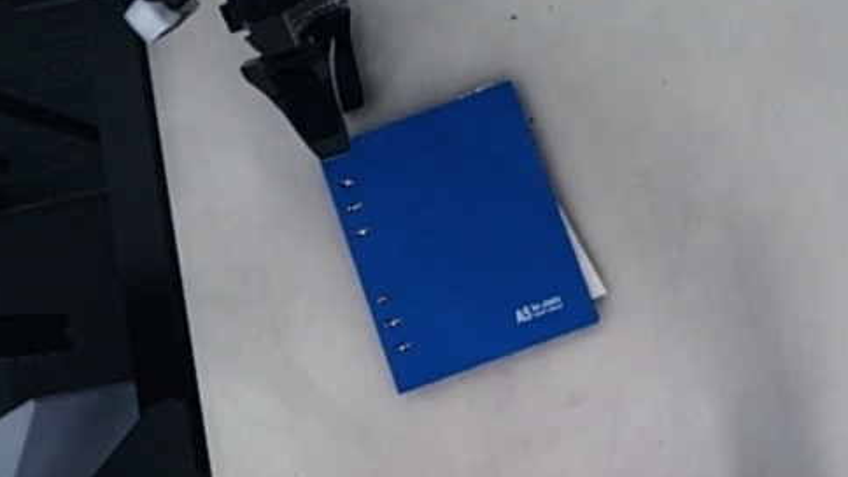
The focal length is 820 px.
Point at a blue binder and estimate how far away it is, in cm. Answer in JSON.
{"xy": [473, 204], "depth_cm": 59.4}
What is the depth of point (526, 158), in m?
0.596
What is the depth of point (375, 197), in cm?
59.7
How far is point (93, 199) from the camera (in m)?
1.270
